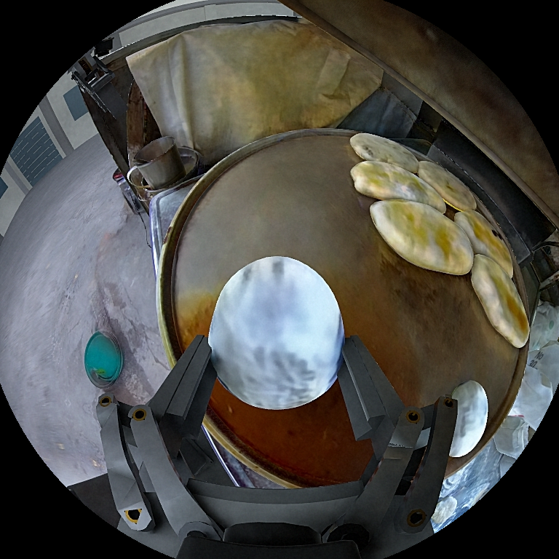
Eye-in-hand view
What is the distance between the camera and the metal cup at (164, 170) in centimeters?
Approx. 31.5 cm
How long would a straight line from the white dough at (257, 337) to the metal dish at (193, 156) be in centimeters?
Approx. 46.9 cm
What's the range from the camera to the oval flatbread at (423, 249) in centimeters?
Approx. 19.5 cm
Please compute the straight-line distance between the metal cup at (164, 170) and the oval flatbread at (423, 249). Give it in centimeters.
Approx. 44.2 cm
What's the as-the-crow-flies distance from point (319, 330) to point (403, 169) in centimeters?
Approx. 32.8 cm
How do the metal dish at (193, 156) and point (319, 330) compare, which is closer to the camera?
Point (319, 330)
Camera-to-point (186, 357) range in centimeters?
Approx. 9.3 cm
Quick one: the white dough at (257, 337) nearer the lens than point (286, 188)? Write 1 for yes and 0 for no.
1
